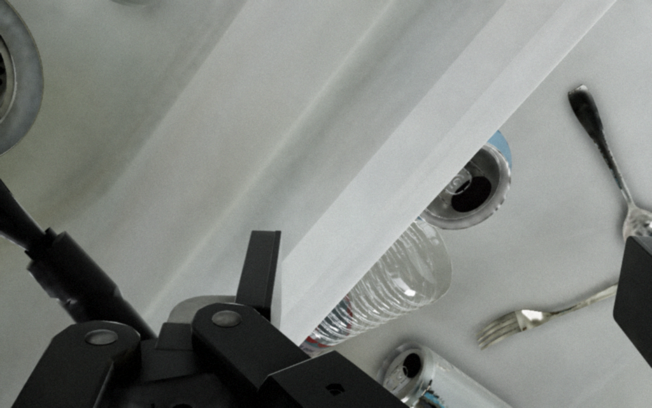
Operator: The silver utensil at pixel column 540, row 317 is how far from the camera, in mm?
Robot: Approximately 567 mm.
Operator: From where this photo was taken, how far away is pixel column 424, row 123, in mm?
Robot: Maybe 199 mm.
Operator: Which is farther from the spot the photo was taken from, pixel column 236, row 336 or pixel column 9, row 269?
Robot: Pixel column 9, row 269 is more distant.
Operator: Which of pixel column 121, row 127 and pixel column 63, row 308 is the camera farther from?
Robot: Pixel column 121, row 127 is deeper.
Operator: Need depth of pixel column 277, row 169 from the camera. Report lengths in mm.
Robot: I'd say 210 mm.
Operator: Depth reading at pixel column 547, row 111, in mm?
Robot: Maybe 486 mm.
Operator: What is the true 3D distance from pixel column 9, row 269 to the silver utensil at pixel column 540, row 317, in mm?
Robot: Estimated: 399 mm.
